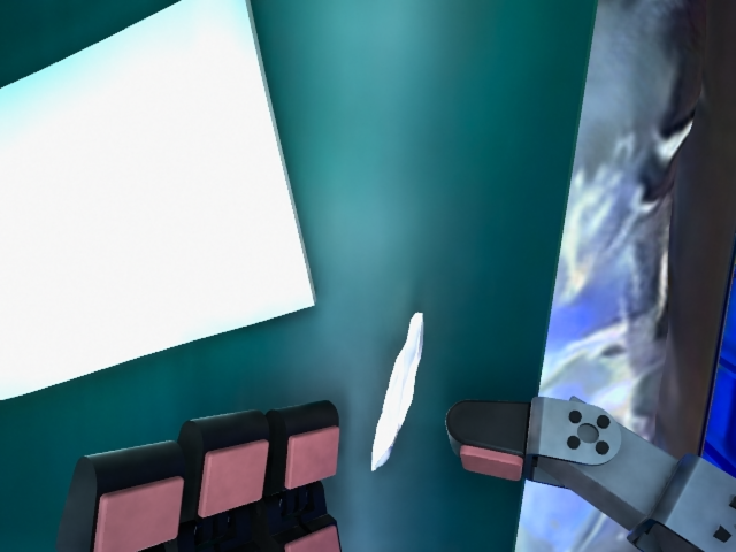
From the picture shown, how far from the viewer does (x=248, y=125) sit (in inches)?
8.27

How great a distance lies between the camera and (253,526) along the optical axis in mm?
199

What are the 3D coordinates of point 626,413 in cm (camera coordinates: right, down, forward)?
(23.2, 12.3, 48.4)

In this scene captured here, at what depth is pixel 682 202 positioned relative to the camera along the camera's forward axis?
1.561ft

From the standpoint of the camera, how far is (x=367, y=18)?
8.18 inches

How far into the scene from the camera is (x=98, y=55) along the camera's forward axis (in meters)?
0.210

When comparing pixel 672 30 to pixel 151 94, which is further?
pixel 672 30

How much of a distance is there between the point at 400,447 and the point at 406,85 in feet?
0.517

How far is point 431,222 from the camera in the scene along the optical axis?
22.4 centimetres

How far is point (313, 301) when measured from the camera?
0.735 ft

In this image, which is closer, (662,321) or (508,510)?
(508,510)

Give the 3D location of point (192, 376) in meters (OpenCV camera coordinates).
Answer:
(-0.079, 0.045, 0.243)

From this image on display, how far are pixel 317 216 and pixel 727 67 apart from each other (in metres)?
0.378

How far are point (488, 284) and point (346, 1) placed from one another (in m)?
0.126

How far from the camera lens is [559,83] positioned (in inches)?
8.29

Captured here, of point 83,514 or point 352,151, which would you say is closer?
point 83,514

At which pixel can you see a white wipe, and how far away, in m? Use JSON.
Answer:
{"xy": [406, 372], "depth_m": 0.195}

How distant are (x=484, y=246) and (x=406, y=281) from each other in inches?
1.41
